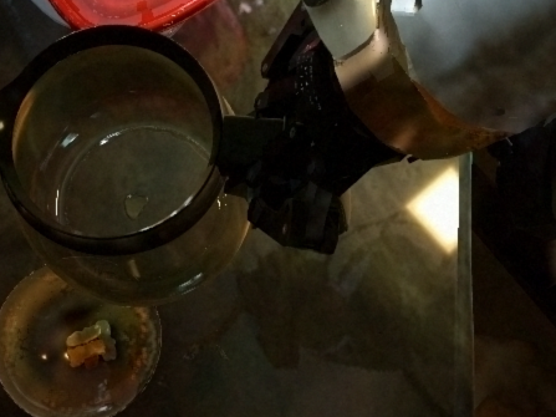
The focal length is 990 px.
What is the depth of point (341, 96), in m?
0.41
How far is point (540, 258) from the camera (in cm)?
145.9
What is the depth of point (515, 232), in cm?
147.7
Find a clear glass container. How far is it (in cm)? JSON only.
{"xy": [152, 227], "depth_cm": 52.6}
